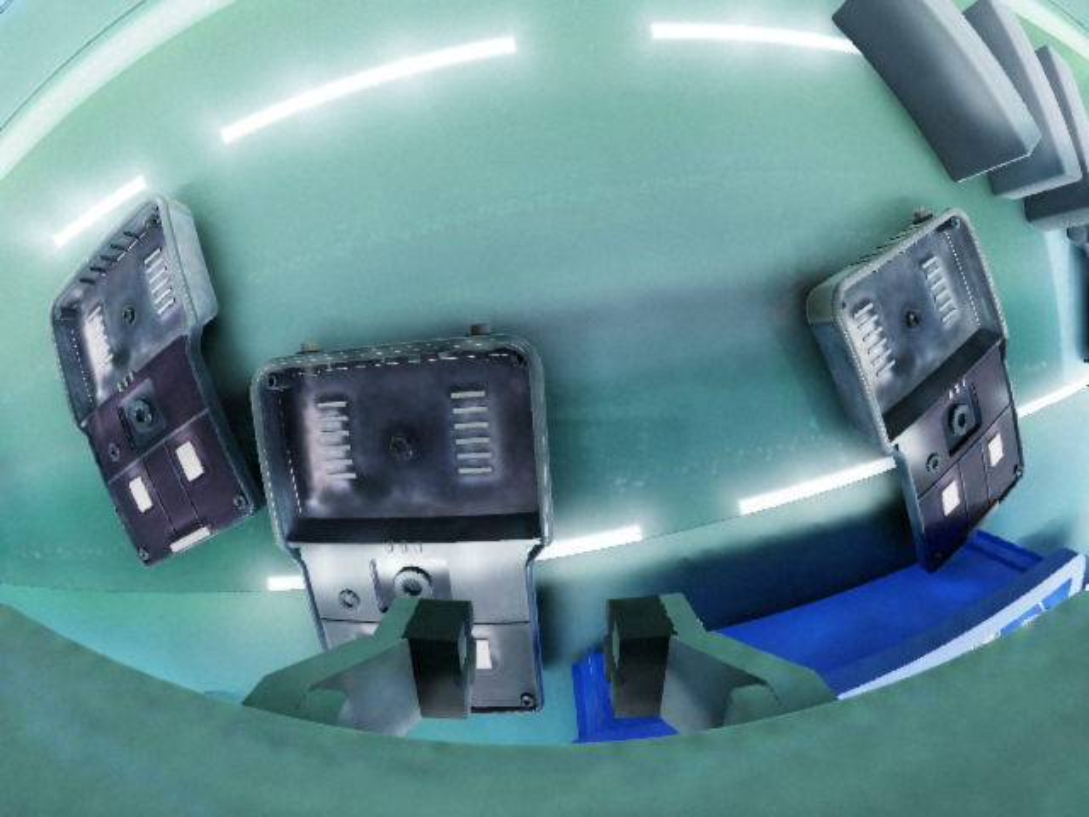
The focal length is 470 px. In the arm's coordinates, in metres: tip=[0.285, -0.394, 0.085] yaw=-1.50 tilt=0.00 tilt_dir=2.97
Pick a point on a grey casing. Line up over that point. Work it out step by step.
Grey casing: pixel (456, 516)
Spot straight below the gripper: (540, 518)
Gap right in the picture ≈ -0.029 m
Gap up in the picture ≈ -0.001 m
Picture right, in the arm's axes = (cos(yaw), sin(yaw)) = (cos(-1.50), sin(-1.50)) = (0.071, -0.997)
Picture up, in the arm's axes = (-sin(yaw), cos(yaw)) = (0.997, 0.071)
Move = gap right × picture right + gap up × picture up = -0.029 × (0.071, -0.997) + (-0.001) × (0.997, 0.071) = (-0.003, 0.029) m
New position = tip + move = (0.285, -0.394) + (-0.003, 0.029) = (0.282, -0.365) m
Length of the move = √((-0.003)² + 0.029²) = 0.029 m
Already lined up (within 0.02 m)? 0.029 ≥ 0.02, so no
